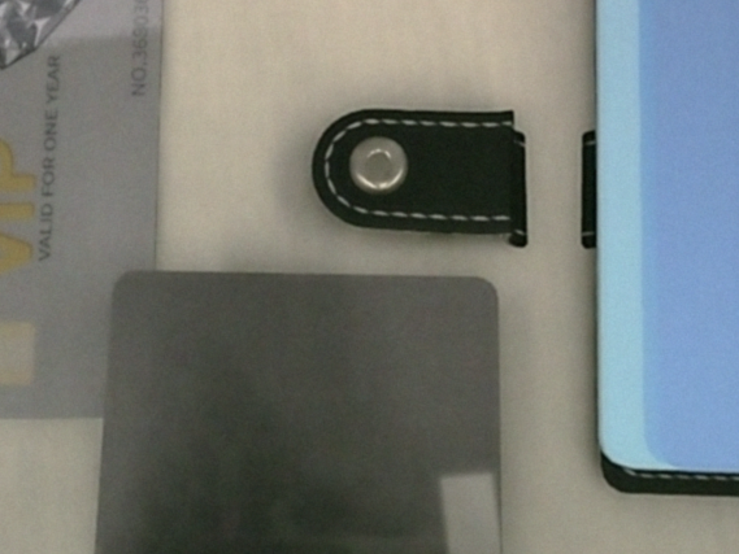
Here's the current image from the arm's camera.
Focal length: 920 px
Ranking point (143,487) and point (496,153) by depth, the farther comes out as point (496,153).
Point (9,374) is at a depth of 161 millimeters.
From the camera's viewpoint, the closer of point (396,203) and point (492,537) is point (492,537).
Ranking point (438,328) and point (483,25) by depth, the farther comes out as point (483,25).
